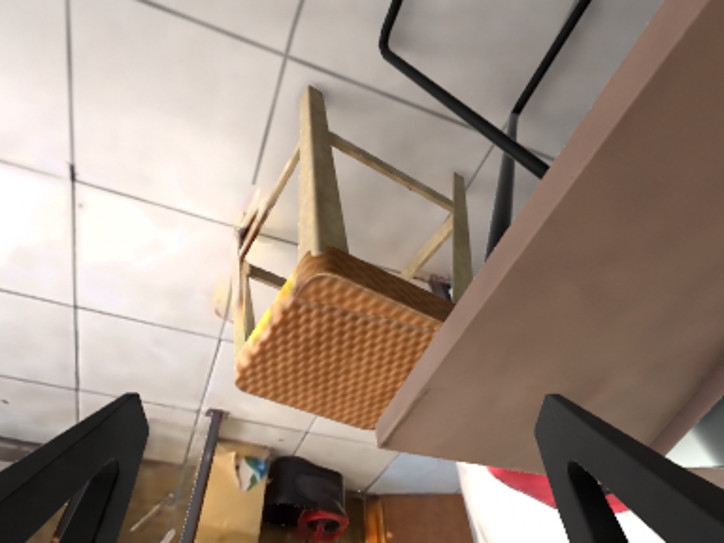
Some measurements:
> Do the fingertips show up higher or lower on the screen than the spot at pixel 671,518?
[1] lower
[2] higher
2
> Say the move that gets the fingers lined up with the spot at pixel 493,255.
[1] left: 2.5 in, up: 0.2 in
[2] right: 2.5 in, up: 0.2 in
2
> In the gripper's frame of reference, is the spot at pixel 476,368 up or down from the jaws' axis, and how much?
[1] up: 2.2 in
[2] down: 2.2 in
2
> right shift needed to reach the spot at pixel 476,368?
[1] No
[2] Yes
2
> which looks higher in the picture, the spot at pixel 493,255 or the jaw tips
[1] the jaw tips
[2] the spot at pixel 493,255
2
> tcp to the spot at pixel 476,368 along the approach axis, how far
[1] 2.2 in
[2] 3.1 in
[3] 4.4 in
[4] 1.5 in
2
